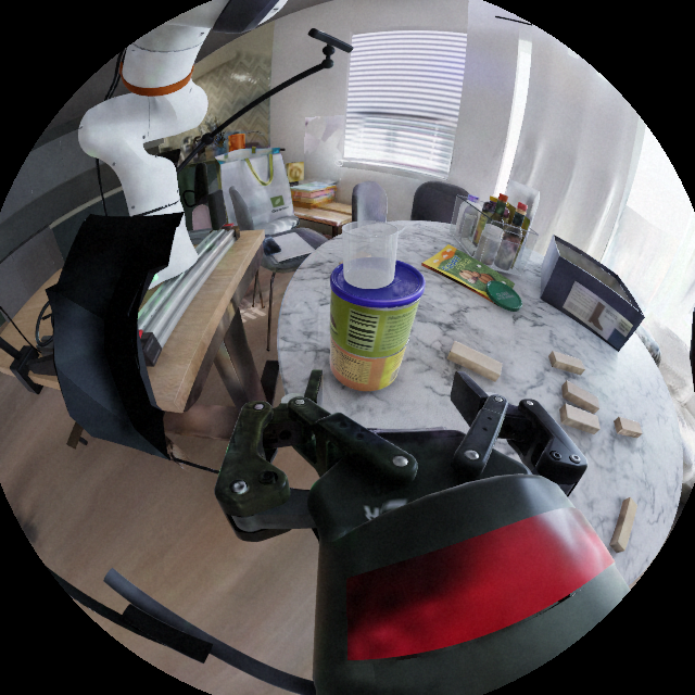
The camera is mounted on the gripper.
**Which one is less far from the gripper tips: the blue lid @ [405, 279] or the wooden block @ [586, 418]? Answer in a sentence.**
The blue lid is closer.

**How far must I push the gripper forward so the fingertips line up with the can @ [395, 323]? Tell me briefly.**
Still 48 millimeters.

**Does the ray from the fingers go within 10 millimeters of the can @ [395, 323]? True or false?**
False

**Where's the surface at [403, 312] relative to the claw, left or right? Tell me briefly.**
right

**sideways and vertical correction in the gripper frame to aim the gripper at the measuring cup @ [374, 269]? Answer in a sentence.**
To line the gripper up with the measuring cup @ [374, 269] in its own frame, it should move 6 millimeters to the left and 69 millimeters up.

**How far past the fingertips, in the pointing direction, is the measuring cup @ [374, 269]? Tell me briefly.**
Roughly 44 millimeters.

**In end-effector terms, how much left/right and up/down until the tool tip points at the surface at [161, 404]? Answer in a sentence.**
Move 287 millimeters to the left and 95 millimeters down to align with the surface at [161, 404].

